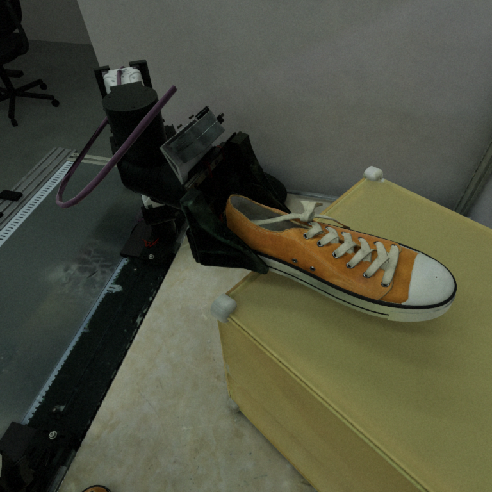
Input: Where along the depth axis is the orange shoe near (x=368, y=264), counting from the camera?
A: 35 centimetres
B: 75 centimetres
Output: A
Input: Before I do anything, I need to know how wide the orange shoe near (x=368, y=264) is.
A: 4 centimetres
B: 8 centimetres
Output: B
